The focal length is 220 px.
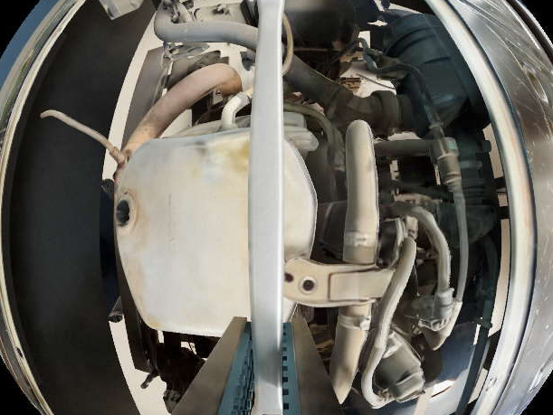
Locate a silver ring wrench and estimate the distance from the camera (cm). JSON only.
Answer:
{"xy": [261, 276], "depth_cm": 5.9}

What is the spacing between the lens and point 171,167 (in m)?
0.136

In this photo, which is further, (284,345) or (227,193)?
(227,193)

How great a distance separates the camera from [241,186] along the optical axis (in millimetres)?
134

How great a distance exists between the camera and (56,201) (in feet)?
0.785

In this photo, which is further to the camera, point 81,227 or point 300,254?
point 81,227

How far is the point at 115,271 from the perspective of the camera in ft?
2.049

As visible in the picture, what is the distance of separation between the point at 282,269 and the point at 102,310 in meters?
0.494

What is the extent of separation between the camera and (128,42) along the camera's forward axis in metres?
0.365

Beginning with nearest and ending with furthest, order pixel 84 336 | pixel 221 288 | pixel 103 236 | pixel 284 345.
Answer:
1. pixel 284 345
2. pixel 221 288
3. pixel 84 336
4. pixel 103 236

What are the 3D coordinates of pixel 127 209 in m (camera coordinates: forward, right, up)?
(0.153, -0.124, -0.002)

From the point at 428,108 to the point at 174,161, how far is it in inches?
8.12

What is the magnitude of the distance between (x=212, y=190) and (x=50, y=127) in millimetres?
372

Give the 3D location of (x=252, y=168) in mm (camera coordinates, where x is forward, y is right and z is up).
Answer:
(62, -7, 11)

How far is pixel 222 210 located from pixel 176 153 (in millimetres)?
54

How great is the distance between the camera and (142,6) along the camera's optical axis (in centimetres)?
35.8

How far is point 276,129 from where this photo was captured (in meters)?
0.063

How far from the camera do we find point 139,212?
0.446 ft
